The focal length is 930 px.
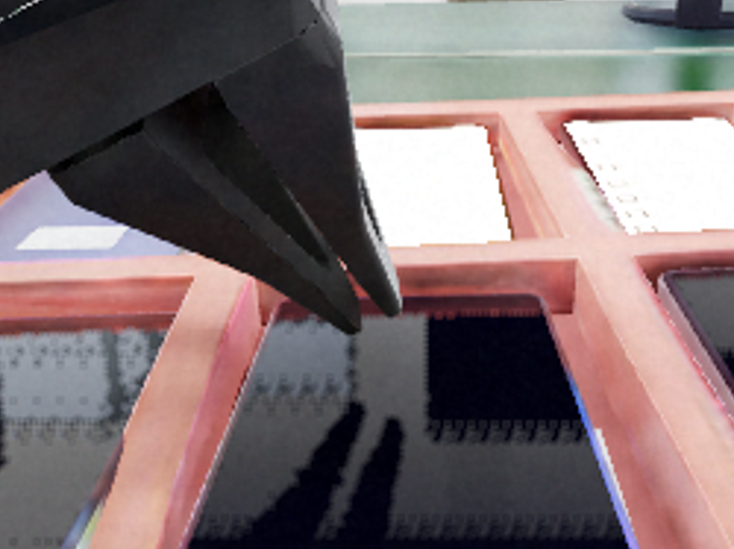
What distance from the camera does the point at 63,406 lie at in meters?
0.21

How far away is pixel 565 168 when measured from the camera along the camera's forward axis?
348mm

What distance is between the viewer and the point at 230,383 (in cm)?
23.3

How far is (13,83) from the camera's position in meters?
0.15

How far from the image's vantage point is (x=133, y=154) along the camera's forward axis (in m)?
0.16

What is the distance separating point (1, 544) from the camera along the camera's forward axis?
15.4cm

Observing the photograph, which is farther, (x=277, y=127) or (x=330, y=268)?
(x=330, y=268)

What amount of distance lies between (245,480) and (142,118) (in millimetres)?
66

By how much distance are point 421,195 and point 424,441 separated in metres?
0.18

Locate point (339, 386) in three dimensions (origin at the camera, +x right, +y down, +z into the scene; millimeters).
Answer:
(-6, 25, 211)

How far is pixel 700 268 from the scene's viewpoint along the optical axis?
0.885ft

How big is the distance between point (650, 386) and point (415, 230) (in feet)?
0.43

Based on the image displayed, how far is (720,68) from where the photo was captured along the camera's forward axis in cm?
68.2

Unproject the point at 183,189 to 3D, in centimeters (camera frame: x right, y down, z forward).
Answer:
(-3.1, -1.4, 16.4)

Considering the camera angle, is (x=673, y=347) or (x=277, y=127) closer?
(x=277, y=127)

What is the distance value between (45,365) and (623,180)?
223 mm

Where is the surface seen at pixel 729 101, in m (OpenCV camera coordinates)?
(0.168, -0.079, 0.435)

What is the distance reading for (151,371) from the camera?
217 millimetres

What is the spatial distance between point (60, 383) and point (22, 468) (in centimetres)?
4.2

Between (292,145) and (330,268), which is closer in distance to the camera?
(292,145)

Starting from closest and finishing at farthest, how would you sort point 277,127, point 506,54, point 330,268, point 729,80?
point 277,127 → point 330,268 → point 729,80 → point 506,54

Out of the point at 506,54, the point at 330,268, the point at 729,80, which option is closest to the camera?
the point at 330,268

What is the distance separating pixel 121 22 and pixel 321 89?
31 millimetres
